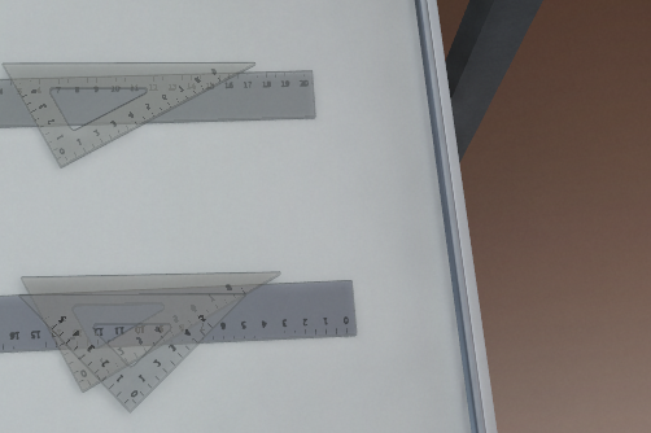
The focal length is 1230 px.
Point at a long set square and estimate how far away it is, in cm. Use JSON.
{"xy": [31, 90], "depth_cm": 64.3}
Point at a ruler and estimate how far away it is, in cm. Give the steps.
Location: (330, 300)
Opposite edges: (229, 313), (355, 307)
Apparent span = sqrt((355 - 229)^2 + (313 - 307)^2) = 126 px
Physical span: about 6.1 cm
Distance = focal length * physical span / apparent span = 1230 * 6.1 / 126 = 59.5 cm
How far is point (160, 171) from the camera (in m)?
0.630
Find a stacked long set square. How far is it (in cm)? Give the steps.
Location: (91, 285)
Opposite edges: (26, 287), (266, 283)
Apparent span = sqrt((266 - 26)^2 + (287 - 283)^2) = 240 px
Physical span: about 11.7 cm
Distance = focal length * physical span / apparent span = 1230 * 11.7 / 240 = 60.0 cm
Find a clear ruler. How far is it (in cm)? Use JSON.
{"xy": [214, 103], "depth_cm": 64.6}
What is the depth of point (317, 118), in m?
0.647
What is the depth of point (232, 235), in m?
0.617
